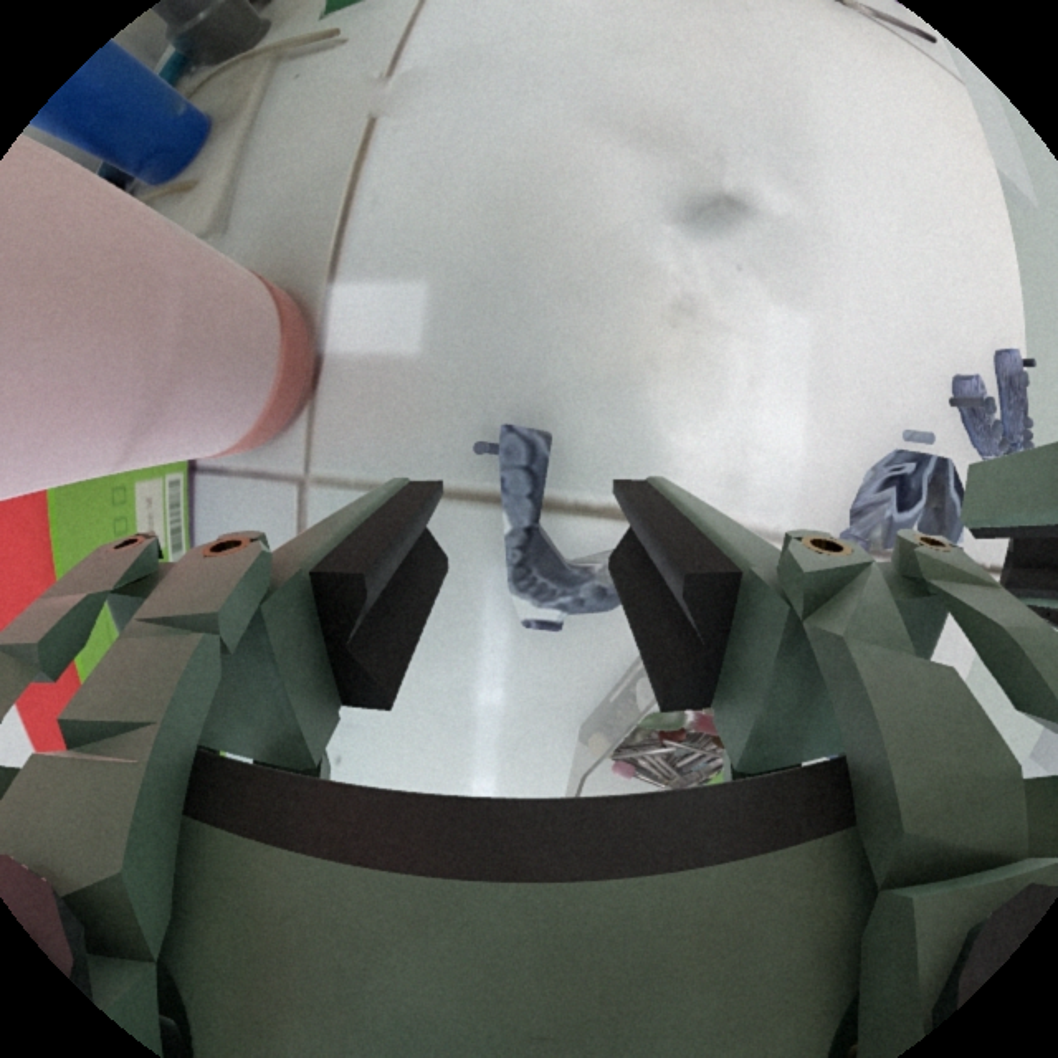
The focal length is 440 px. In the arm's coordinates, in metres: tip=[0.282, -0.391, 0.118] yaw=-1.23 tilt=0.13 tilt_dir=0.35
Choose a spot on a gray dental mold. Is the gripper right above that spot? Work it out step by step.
Gray dental mold: at (521, 460)
Going straight down, the gripper lands at: (529, 496)
Gap right in the image ≈ -0.002 m
Gap up in the image ≈ 0.011 m
Image right, in the arm's axes = (cos(yaw), sin(yaw)) = (cos(-1.23), sin(-1.23)) = (0.334, -0.942)
Image up, in the arm's axes = (-sin(yaw), cos(yaw)) = (0.942, 0.334)
Move = gap right * image right + gap up * image up = -0.002 * (0.334, -0.942) + 0.011 * (0.942, 0.334) = (0.010, 0.006) m
Goal = tip + move = (0.282, -0.391) + (0.010, 0.006) = (0.292, -0.385) m
Length of the move = sqrt(0.010^2 + 0.006^2) = 0.012 m
Lined up (within 0.02 m)? 0.012 < 0.02, so yes
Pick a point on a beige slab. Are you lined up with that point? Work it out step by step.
Beige slab: at (222, 156)
Going straight down, the gripper lands at: (529, 496)
Gap right in the image ≈ -0.149 m
Gap up in the image ≈ 0.173 m
Image right, in the arm's axes = (cos(yaw), sin(yaw)) = (cos(-1.23), sin(-1.23)) = (0.334, -0.942)
Image up, in the arm's axes = (-sin(yaw), cos(yaw)) = (0.942, 0.334)
Move = gap right * image right + gap up * image up = -0.149 * (0.334, -0.942) + 0.173 * (0.942, 0.334) = (0.113, 0.198) m
Goal = tip + move = (0.282, -0.391) + (0.113, 0.198) = (0.395, -0.193) m
Length of the move = sqrt(0.113^2 + 0.198^2) = 0.228 m
Lined up (within 0.02 m)? 0.228 >= 0.02, so no
